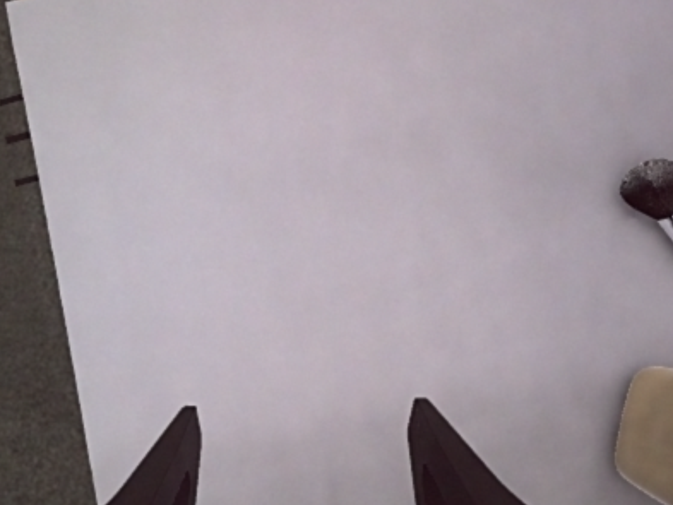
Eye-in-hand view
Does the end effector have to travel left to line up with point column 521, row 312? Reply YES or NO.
NO

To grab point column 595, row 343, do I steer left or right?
right

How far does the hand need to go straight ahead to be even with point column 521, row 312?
0.182 metres

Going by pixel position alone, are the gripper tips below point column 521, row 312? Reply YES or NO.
YES

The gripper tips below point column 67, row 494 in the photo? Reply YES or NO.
NO

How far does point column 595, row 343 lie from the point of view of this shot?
0.334 metres

